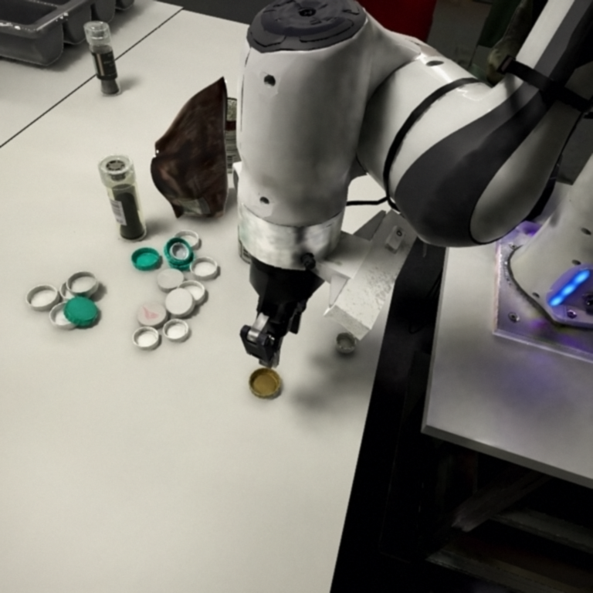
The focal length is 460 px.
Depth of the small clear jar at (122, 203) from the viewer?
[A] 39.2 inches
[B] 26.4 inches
B
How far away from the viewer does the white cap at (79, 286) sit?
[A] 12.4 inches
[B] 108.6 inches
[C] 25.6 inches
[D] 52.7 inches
C
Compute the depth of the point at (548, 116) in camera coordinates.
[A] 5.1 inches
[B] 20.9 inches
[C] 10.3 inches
C
